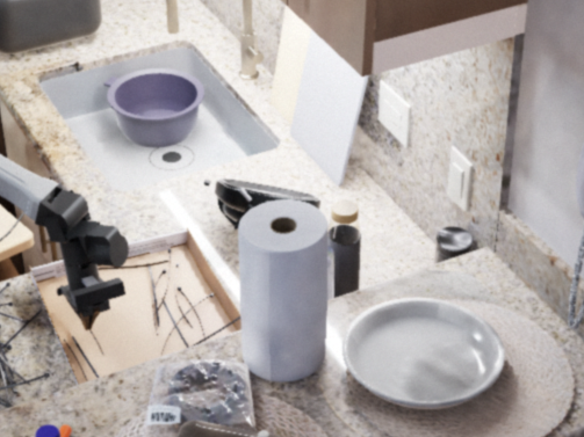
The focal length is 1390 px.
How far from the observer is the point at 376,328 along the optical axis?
244.9 centimetres

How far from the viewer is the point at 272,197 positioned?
8.967 ft

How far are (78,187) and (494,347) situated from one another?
107.0cm

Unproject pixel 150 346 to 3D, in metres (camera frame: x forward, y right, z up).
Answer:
(2.608, -0.266, -0.240)

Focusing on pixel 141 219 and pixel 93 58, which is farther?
pixel 93 58

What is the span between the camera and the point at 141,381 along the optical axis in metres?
2.367

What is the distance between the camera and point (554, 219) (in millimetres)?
2455

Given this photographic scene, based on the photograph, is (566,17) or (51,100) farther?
(51,100)

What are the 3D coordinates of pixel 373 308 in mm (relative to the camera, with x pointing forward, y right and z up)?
(2456, 144, -161)

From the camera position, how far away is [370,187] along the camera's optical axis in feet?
9.903

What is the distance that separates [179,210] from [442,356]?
0.788 meters

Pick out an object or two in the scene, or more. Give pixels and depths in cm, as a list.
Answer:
- paper towel roll (295, 330): 229.6 cm
- round dish (401, 365): 238.2 cm

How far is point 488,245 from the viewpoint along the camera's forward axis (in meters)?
2.656

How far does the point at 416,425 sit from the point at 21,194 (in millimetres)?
799

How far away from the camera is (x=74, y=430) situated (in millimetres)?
2276

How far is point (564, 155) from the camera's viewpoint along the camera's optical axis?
2.368 m

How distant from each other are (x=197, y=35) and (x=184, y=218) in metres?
0.776
